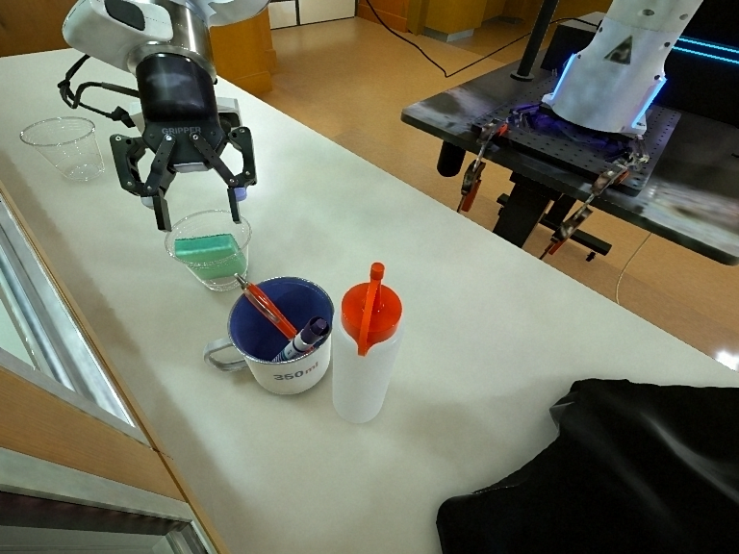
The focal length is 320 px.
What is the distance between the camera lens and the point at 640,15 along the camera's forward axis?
466 millimetres

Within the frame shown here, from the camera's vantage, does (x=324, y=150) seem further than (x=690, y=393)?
Yes

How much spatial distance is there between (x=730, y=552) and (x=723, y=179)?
0.628 metres

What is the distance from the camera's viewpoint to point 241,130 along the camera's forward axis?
0.363 meters

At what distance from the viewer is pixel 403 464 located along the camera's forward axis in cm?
30.8

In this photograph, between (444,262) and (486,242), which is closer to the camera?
(444,262)

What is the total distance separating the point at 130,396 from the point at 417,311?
0.308 metres

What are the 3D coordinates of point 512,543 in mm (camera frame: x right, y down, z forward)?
(103, 192, 231)

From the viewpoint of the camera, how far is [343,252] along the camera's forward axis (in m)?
0.485

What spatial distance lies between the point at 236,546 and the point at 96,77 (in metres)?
1.084

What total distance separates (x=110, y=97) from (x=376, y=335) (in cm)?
93.5

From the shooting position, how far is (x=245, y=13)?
0.361 meters

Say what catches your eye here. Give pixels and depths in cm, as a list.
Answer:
- orange plastic cap (375, 318): 20.9 cm
- plastic cup (76, 154): 50.5 cm
- white plastic bottle (361, 401): 27.9 cm
- red pen (264, 301): 31.0 cm

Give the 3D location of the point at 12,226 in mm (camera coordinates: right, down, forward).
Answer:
(-358, -51, 323)

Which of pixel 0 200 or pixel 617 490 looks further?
pixel 0 200

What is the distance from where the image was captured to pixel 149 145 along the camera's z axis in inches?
13.59

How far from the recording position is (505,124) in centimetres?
60.2

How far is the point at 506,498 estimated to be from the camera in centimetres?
25.3
